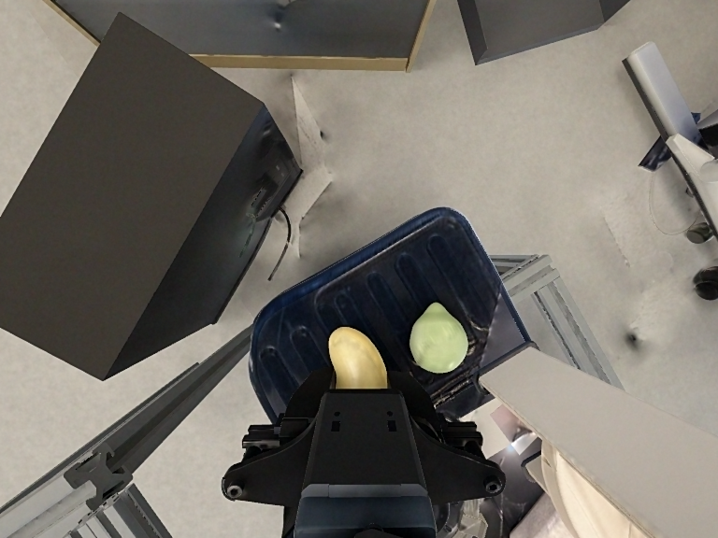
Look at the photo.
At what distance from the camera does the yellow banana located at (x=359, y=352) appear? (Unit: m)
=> 0.161 metres
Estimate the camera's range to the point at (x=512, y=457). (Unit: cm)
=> 21.7 centimetres
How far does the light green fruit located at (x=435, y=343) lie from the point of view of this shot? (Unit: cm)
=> 17.8 centimetres
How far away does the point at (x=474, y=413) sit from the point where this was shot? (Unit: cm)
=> 21.4 centimetres
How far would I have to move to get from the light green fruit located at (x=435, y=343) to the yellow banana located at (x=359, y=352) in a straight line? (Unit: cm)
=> 4.7 centimetres
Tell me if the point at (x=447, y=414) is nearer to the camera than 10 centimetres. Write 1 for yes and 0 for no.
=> 0
